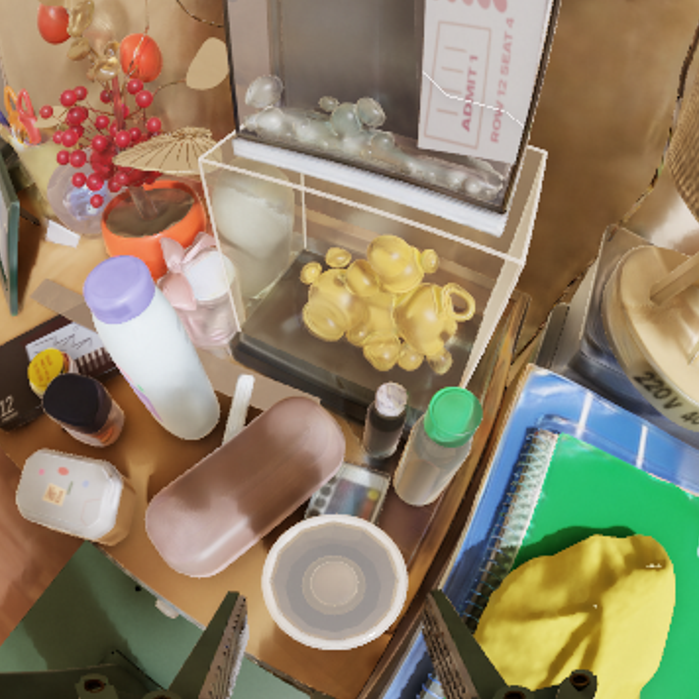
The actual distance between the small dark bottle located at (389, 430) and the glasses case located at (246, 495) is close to 10.5 cm.
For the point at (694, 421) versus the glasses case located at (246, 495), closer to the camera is the point at (694, 421).
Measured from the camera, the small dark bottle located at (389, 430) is 29.8 cm away.
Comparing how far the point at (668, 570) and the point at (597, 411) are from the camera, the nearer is the point at (668, 570).
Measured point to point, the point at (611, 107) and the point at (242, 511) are 39.0 cm apart.
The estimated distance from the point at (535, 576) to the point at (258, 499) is 17.8 cm.
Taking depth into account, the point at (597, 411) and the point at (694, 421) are 7.1 cm apart.
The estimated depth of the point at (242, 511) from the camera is 27.7 cm.
